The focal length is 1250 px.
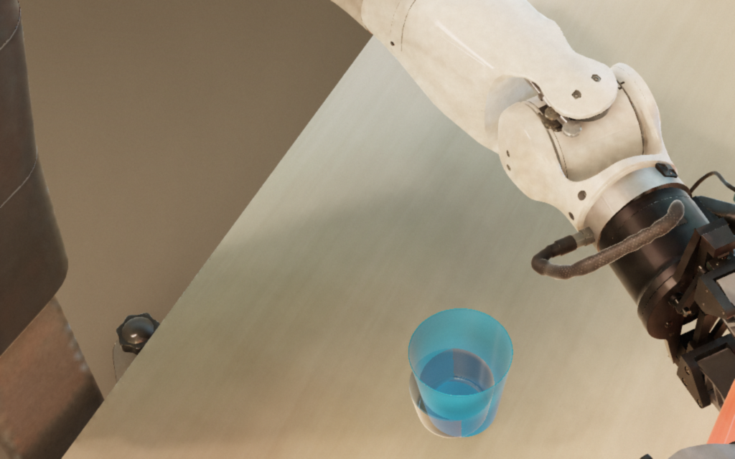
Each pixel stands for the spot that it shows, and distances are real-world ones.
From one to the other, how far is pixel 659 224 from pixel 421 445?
30.6cm

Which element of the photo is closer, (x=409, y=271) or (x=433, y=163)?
(x=409, y=271)

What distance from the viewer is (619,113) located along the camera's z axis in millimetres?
866

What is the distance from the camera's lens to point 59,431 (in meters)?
1.03

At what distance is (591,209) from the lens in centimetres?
83.8

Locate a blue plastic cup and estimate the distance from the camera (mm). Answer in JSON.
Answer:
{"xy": [452, 402], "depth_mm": 913}

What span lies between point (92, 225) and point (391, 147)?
106.2cm

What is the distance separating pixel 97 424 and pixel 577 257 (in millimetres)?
424

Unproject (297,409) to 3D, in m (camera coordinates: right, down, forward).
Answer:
(-0.056, 0.144, 1.000)

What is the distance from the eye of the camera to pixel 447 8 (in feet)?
2.95

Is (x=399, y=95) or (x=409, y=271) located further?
(x=399, y=95)

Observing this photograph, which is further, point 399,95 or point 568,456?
point 399,95

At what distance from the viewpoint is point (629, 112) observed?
2.845ft

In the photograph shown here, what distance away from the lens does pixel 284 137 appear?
2205 millimetres

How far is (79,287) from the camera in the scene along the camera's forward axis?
203.0cm

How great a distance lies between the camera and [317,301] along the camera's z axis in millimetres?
1065

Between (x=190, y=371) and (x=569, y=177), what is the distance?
1.191ft

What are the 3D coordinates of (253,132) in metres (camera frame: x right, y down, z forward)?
(-0.203, -0.173, 2.219)
